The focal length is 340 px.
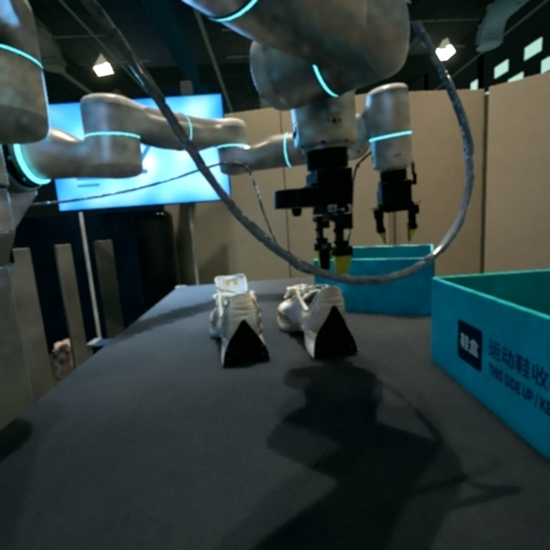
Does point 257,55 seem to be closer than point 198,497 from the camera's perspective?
No

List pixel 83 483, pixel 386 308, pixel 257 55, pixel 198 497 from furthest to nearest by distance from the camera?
pixel 386 308 → pixel 257 55 → pixel 83 483 → pixel 198 497

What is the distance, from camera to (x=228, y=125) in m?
1.051

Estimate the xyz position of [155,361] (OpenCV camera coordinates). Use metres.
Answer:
(-0.231, 0.167, 0.656)

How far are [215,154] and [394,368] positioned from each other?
2.066 metres

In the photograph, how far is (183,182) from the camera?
230.4 centimetres

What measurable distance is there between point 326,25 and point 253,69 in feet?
0.510

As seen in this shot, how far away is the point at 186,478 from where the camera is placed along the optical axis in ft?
1.126

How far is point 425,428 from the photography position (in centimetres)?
39.6

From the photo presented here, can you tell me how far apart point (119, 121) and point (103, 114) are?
34mm

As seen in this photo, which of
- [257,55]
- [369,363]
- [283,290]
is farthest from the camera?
[283,290]

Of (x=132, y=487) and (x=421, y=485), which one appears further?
(x=132, y=487)

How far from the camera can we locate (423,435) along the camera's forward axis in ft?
1.261

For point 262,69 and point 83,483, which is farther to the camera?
point 262,69

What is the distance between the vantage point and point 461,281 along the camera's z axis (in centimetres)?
55.3

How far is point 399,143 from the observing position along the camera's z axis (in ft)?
2.708

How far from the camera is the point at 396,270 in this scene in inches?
32.73

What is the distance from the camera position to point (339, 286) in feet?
2.939

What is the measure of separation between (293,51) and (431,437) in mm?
420

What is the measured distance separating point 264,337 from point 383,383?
307mm

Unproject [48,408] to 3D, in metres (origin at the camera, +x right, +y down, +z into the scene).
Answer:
(-0.334, 0.197, 0.502)

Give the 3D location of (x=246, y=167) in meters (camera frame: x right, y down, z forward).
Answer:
(-0.090, -0.338, 1.067)

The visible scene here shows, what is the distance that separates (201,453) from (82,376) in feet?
1.137
